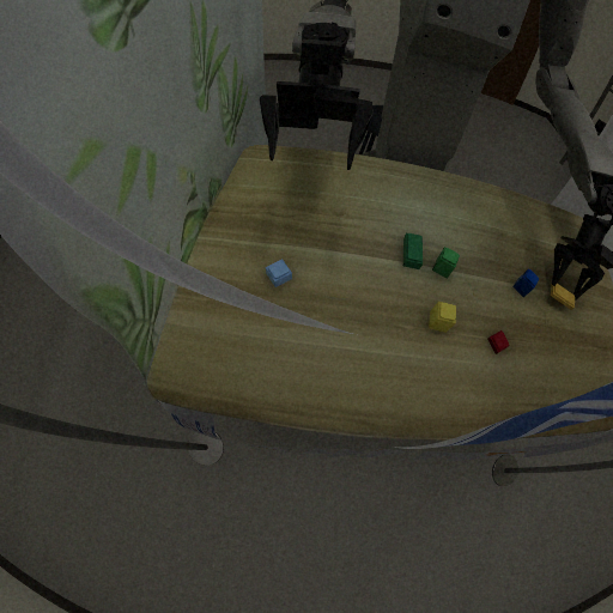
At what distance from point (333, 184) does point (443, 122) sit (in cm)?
31.8

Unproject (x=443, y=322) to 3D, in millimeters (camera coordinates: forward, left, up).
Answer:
(453, -212, -25)

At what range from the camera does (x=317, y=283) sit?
0.51 m

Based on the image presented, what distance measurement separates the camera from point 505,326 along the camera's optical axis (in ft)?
1.60

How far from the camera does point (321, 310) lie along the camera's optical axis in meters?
0.49

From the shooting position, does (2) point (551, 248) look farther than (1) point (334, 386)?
Yes

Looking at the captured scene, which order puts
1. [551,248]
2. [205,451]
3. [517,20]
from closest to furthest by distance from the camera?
[517,20]
[551,248]
[205,451]

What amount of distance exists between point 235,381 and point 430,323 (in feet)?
1.04

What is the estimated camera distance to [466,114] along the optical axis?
56.1 cm

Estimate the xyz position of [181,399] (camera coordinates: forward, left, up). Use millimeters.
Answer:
(422, 184, -136)

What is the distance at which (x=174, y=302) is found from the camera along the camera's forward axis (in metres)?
0.49

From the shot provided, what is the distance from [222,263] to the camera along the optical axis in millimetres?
526

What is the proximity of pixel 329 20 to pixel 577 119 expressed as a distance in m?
0.58

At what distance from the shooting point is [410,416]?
421 mm

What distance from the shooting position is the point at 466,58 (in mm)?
429

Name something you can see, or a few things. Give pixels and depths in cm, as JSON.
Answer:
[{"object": "green square brick", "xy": [445, 265], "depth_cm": 50.1}, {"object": "light blue square brick", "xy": [284, 274], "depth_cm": 49.5}, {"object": "dark green long brick", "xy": [416, 252], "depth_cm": 52.0}, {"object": "yellow square brick", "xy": [444, 313], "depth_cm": 44.8}]

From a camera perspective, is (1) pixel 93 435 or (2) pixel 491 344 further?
(2) pixel 491 344

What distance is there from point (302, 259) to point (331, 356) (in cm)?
17.7
